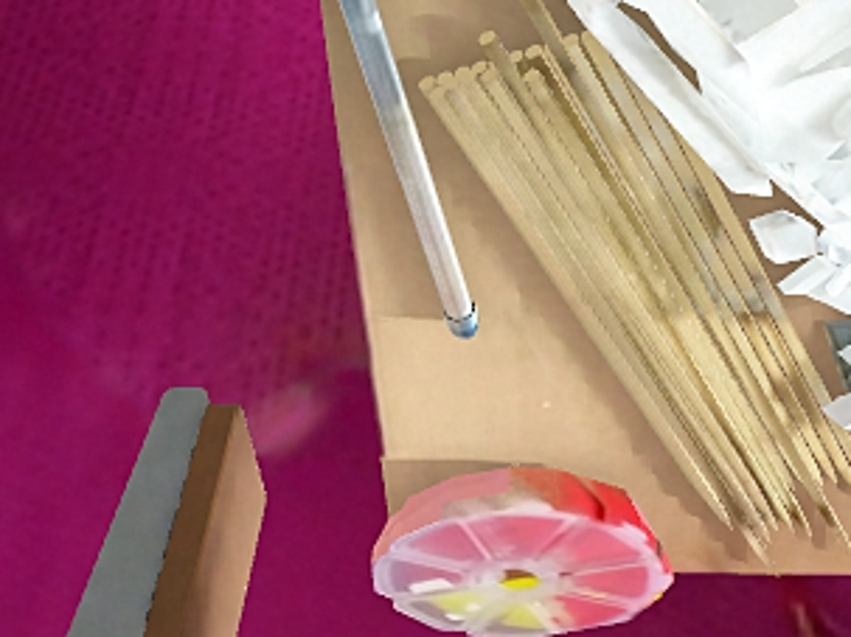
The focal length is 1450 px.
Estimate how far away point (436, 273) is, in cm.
39.8
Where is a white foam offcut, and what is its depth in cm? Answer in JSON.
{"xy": [686, 32], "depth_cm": 31.3}
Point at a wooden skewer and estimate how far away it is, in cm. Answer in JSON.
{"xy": [582, 307], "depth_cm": 41.4}
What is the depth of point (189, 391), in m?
0.132
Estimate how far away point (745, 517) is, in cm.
52.0
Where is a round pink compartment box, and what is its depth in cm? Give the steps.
Location: (579, 557)
Edge pixels: (374, 577), (653, 530)
Apparent size = √((653 - 374)² + (577 - 530)²) = 283 px
Real size ≈ 10.4 cm
Depth = focal length · real size / apparent size = 1450 · 10.4 / 283 = 53.3 cm
